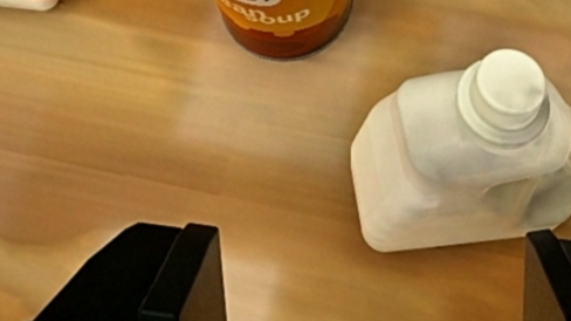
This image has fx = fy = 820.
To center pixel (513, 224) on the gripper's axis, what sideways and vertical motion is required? 3.7 cm to the right and 3.1 cm down.
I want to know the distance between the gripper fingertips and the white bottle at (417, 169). 5.7 cm.
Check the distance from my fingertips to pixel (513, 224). 10.0 cm.
